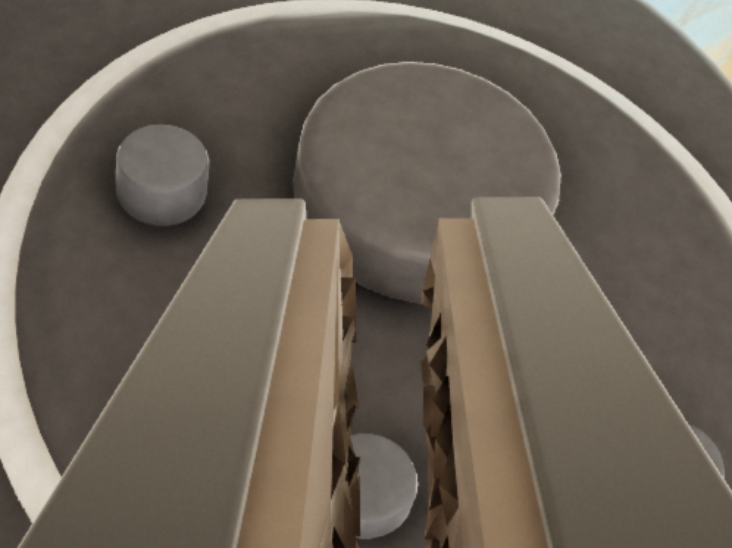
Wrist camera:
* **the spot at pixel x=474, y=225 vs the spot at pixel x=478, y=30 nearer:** The spot at pixel x=474, y=225
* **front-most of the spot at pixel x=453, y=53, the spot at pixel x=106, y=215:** The spot at pixel x=106, y=215
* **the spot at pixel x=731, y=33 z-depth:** 0.820 m
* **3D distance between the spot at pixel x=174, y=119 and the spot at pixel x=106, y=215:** 0.016 m
